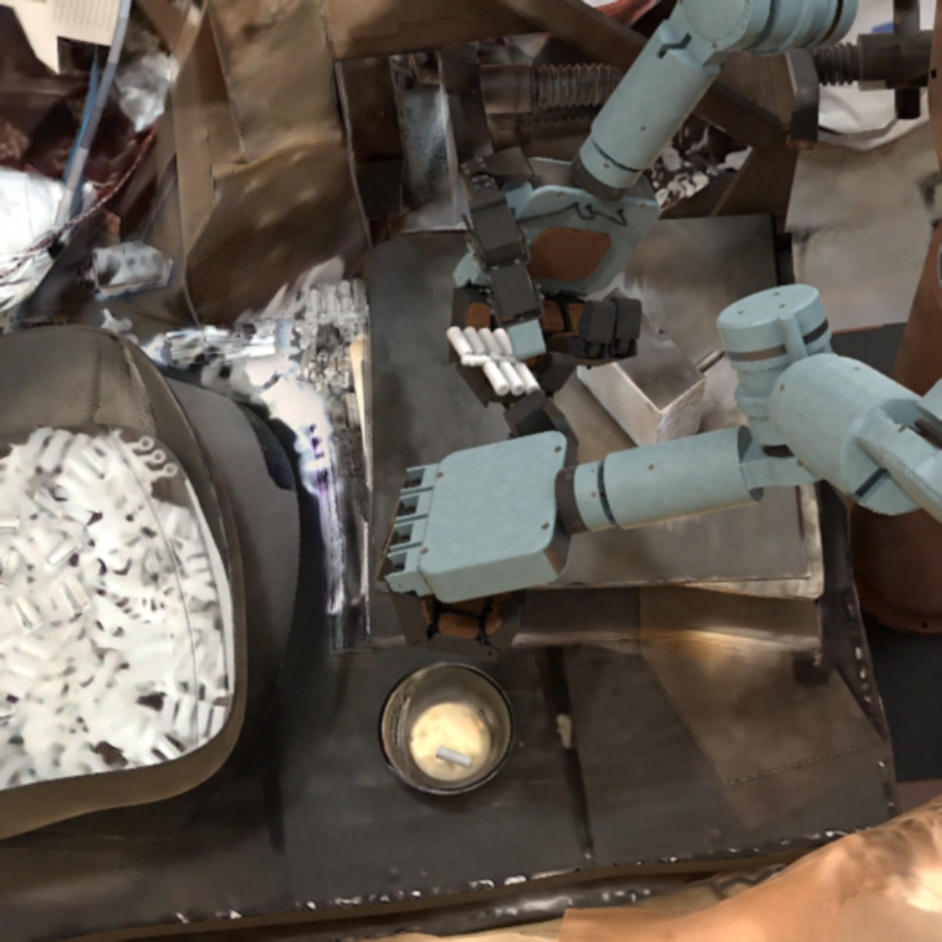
[request] 0.05 meters of clearance, enough for the small bowl at 421,727? (yes/no)
[reply] No.
[request] If I'm looking through this camera, how far away is the flat rectangular board at 764,588, in meters? Leave out the unit.
[reply] 1.94
